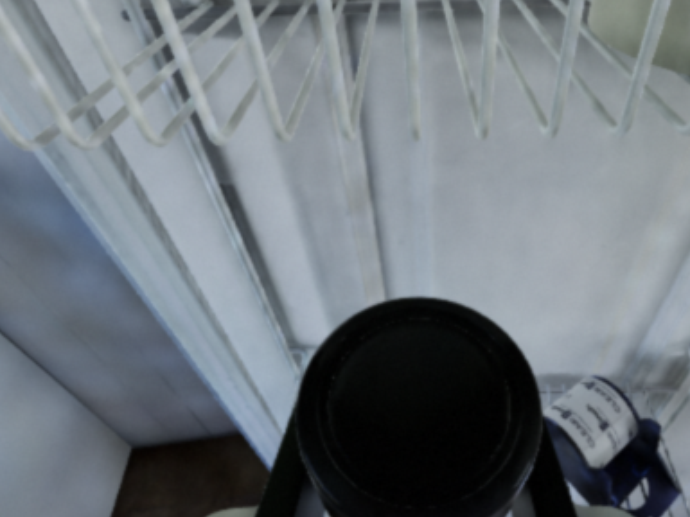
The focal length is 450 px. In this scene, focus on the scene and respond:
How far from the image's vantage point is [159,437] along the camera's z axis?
1213 mm

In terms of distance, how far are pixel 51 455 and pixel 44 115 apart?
0.924 metres

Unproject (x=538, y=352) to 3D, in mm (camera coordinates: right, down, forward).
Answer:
(155, 75, 335)

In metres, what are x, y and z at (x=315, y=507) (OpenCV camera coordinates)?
(-0.005, 0.049, 0.094)

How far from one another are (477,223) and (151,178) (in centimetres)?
18.0

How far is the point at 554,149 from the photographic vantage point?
20.8cm

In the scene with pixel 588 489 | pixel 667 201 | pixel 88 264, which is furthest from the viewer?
pixel 88 264

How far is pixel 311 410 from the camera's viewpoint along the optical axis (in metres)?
0.081

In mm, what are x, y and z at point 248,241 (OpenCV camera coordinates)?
(-54, -11, 284)

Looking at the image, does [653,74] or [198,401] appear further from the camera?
[198,401]

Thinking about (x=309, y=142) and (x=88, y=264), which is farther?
(x=88, y=264)

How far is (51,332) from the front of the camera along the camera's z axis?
0.916m

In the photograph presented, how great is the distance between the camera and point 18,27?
0.251 m

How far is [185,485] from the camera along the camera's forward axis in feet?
3.798

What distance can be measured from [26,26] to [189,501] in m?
1.121

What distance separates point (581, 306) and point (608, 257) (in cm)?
4.9

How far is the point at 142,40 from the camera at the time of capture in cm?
17.3

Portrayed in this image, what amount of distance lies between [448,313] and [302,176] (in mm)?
166

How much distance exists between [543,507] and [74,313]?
94.4 cm

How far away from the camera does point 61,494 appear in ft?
3.312

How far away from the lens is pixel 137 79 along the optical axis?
21.7 cm

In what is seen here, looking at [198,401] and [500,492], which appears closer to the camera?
[500,492]

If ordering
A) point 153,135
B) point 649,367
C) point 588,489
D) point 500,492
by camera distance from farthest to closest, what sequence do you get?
point 649,367 > point 588,489 > point 153,135 > point 500,492
